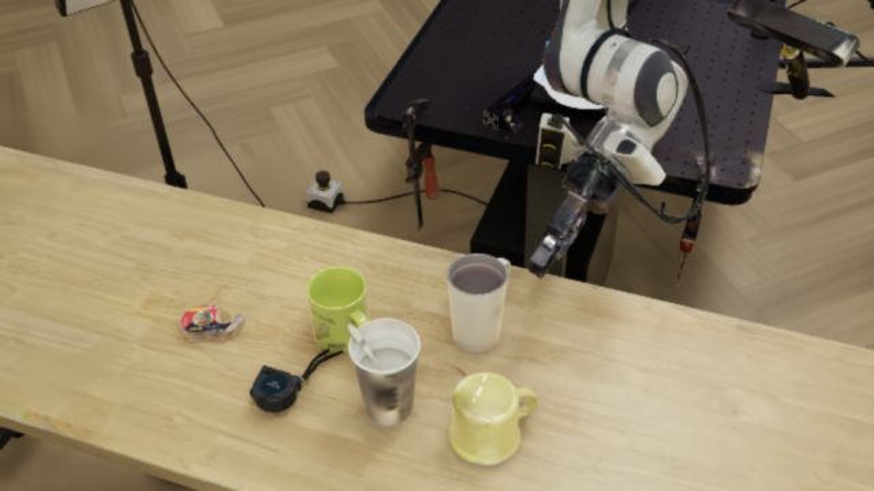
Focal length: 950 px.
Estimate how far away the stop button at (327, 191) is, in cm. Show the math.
True size ≈ 10.2 cm
Edges: (310, 187), (344, 196)
Apparent size = √((344 − 310)² + (196 − 187)²) = 35 px
Distance from the camera = focal length × true size ÷ apparent size = 950 × 10.2 ÷ 35 = 276.9 cm
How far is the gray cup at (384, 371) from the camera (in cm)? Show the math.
True size ≈ 14.9 cm
Edges: (384, 319), (384, 426)
Apparent size = 426 − 319 = 107 px
Distance from the camera = focal length × true size ÷ apparent size = 950 × 14.9 ÷ 107 = 132.3 cm
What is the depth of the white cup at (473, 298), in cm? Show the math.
True size ≈ 14.4 cm
Edges: (465, 349), (481, 253)
Apparent size = √((481 − 465)² + (349 − 253)²) = 97 px
Distance from the camera = focal length × true size ÷ apparent size = 950 × 14.4 ÷ 97 = 141.0 cm
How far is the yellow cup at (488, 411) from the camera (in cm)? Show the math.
True size ≈ 12.3 cm
Edges: (468, 463), (503, 376)
Apparent size = √((503 − 468)² + (463 − 376)²) = 94 px
Distance from the camera = focal length × true size ÷ apparent size = 950 × 12.3 ÷ 94 = 124.3 cm
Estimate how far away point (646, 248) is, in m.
2.519
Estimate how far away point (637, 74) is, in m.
1.229
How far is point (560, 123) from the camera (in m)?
1.271
